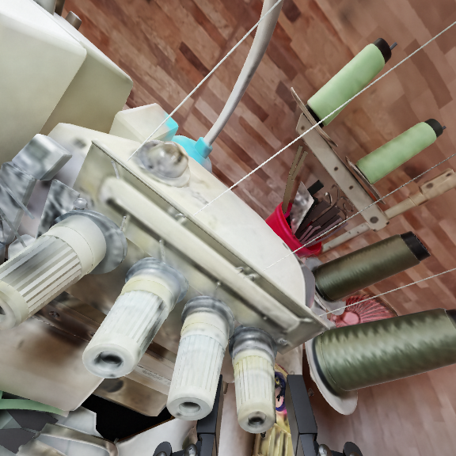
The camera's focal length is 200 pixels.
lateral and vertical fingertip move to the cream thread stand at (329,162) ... right 142 mm, up 99 mm
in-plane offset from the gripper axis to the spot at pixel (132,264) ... left 62 mm, up 55 mm
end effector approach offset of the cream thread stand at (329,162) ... 299 mm
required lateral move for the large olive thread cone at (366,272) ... right
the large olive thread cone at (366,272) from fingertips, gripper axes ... right 193 mm, down 70 mm, forward 218 mm
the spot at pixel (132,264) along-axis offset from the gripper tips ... 27 mm
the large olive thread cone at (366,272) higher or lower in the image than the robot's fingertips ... higher
